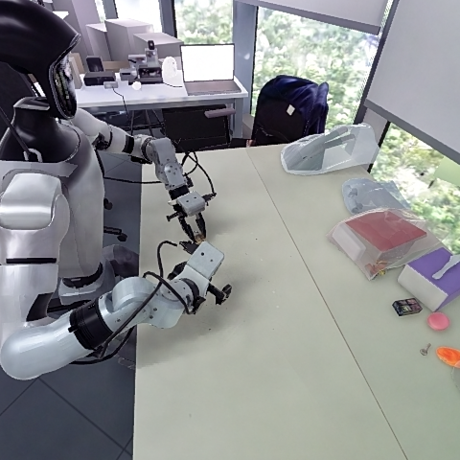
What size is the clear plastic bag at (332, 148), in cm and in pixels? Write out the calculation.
Physical span ≈ 33.0 cm
Edges: (280, 157), (375, 141)
Span in pixels = √((375 - 280)² + (157 - 141)²) = 96 px
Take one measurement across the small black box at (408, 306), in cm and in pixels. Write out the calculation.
Physical span ≈ 5.4 cm
Edges: (393, 309), (419, 304)
Span in pixels = √((419 - 393)² + (309 - 304)²) = 26 px
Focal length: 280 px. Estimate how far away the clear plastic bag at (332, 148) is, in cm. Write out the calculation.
Depth = focal length · physical span / span in pixels = 280 · 33.0 / 96 = 96.2 cm
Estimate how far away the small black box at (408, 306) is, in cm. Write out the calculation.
Depth = focal length · physical span / span in pixels = 280 · 5.4 / 26 = 58.2 cm
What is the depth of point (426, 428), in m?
0.457
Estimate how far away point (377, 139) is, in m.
1.535
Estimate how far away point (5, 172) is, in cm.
41.1
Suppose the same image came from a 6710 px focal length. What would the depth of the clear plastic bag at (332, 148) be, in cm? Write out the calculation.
Depth = focal length · physical span / span in pixels = 6710 · 33.0 / 96 = 2306.6 cm
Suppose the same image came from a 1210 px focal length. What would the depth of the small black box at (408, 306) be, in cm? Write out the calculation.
Depth = focal length · physical span / span in pixels = 1210 · 5.4 / 26 = 251.3 cm
